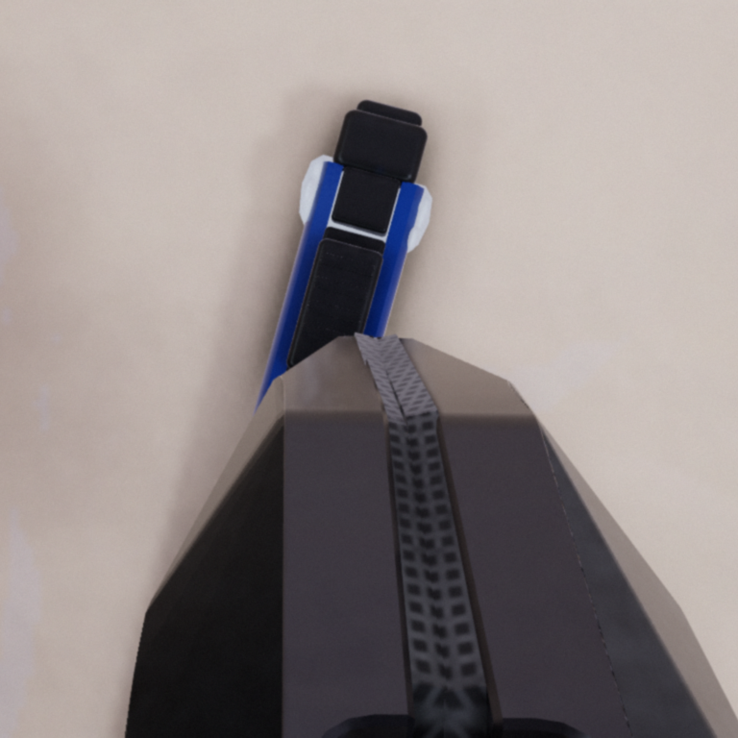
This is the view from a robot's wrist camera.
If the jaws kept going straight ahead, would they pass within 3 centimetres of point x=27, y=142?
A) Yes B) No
B) No
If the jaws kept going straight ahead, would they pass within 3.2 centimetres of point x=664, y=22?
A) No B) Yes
A) No
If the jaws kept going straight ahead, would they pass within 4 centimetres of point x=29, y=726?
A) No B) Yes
A) No
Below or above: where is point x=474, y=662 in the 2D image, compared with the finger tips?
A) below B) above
A) below
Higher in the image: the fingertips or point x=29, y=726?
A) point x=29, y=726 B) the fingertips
B) the fingertips
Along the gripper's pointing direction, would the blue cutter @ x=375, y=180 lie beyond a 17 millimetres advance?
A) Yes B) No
A) Yes
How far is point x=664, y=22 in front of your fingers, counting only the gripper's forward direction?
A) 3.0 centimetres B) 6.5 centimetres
B) 6.5 centimetres
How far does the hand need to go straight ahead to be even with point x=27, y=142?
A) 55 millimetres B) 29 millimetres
A) 55 millimetres
